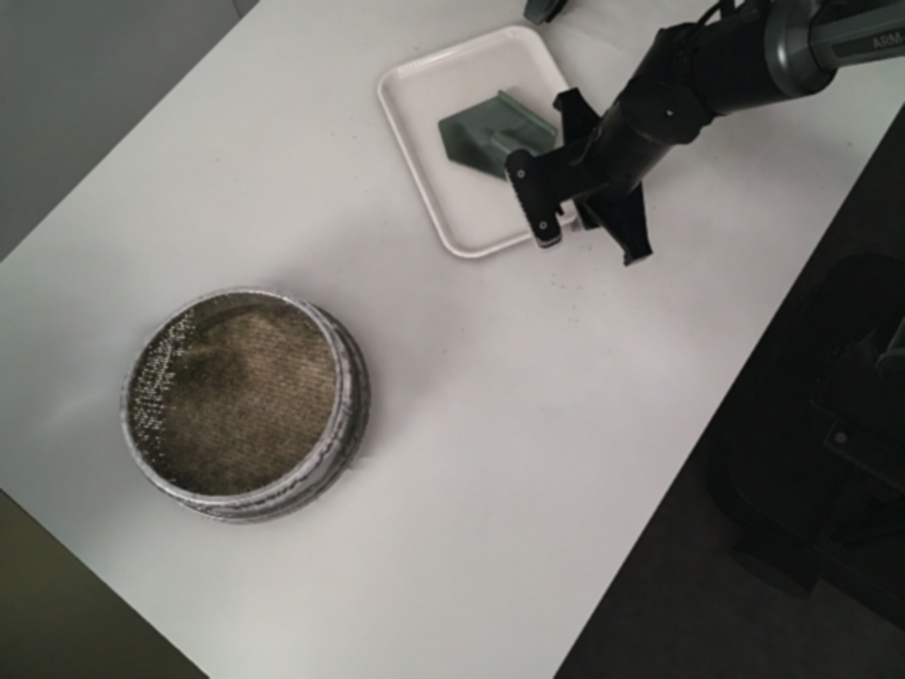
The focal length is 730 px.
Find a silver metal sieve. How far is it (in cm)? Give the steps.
Pixel: (266, 500)
Edge pixels: (158, 487), (326, 319)
Apparent span = √((326 - 158)² + (487 - 319)²) = 238 px
Physical span ≈ 19.3 cm
Depth = focal length · physical span / apparent span = 730 · 19.3 / 238 = 59.2 cm
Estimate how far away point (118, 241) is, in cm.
77.7
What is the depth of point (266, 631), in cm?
62.5
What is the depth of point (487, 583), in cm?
62.6
